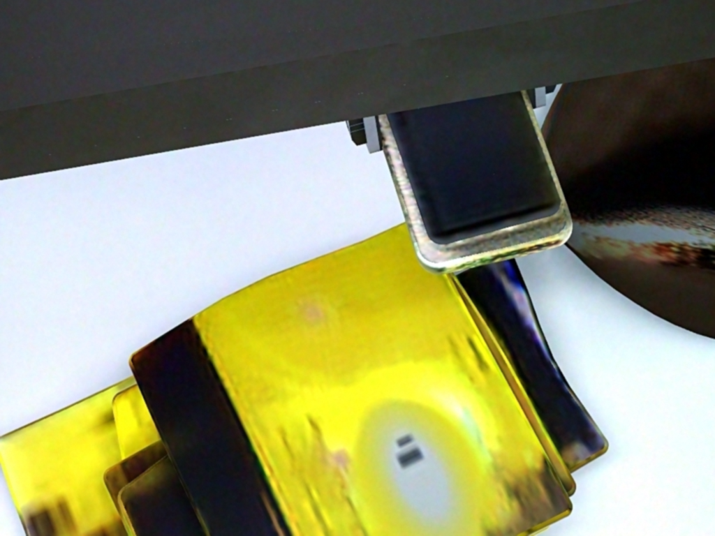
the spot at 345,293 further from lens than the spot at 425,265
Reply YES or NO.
YES

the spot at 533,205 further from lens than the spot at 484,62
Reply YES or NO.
YES

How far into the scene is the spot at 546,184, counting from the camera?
about 76.8 centimeters

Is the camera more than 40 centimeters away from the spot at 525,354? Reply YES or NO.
YES

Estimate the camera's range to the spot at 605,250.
about 86.3 centimeters

